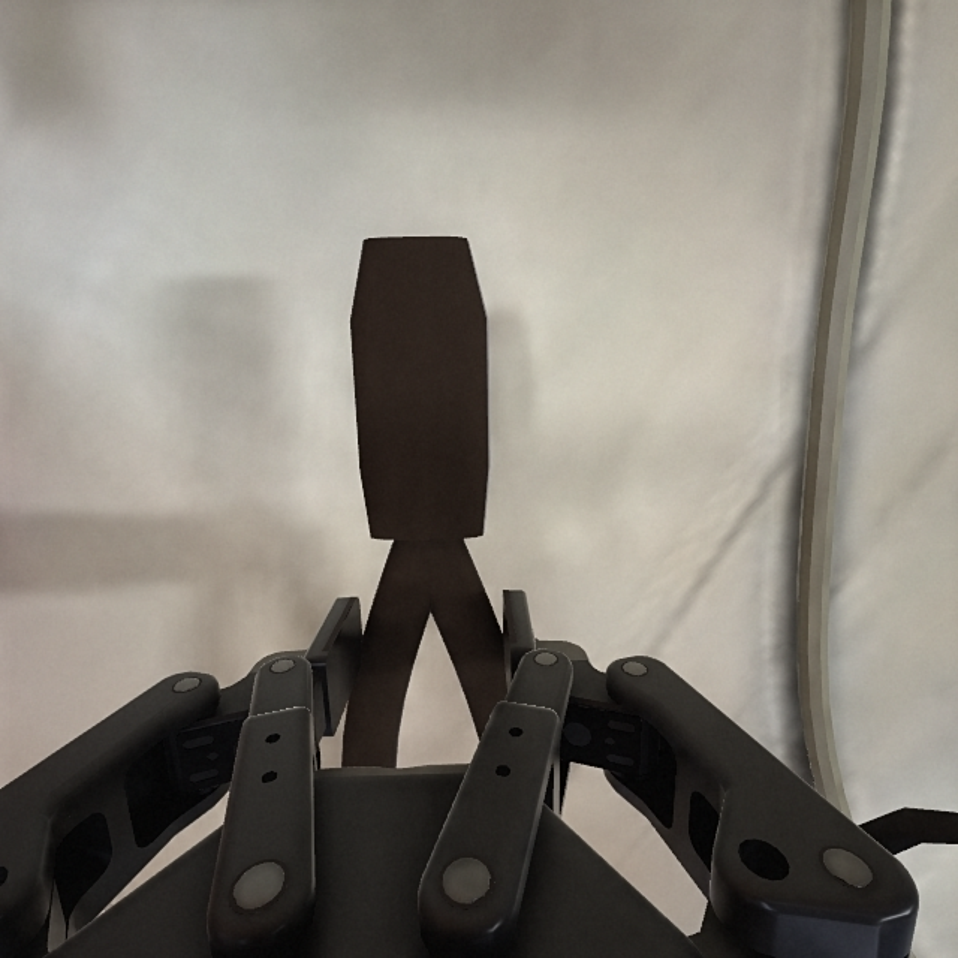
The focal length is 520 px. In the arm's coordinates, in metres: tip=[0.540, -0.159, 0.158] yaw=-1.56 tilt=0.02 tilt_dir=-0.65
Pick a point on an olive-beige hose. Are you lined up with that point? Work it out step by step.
Olive-beige hose: at (862, 78)
Spot straight below the gripper: (442, 551)
Offset right in the picture ≈ 0.159 m
Offset up in the picture ≈ 0.175 m
Picture right, in the arm's axes = (cos(yaw), sin(yaw)) = (cos(-1.56), sin(-1.56)) = (0.011, -1.000)
Picture up, in the arm's axes = (-sin(yaw), cos(yaw)) = (1.000, 0.011)
Move = offset right × picture right + offset up × picture up = 0.159 × (0.011, -1.000) + 0.175 × (1.000, 0.011) = (0.177, -0.157) m
New position = tip + move = (0.540, -0.159) + (0.177, -0.157) = (0.717, -0.316) m
Distance to move = √(0.177² + (-0.157)²) = 0.237 m
Lined up (within 0.02 m)? 0.237 ≥ 0.02, so no
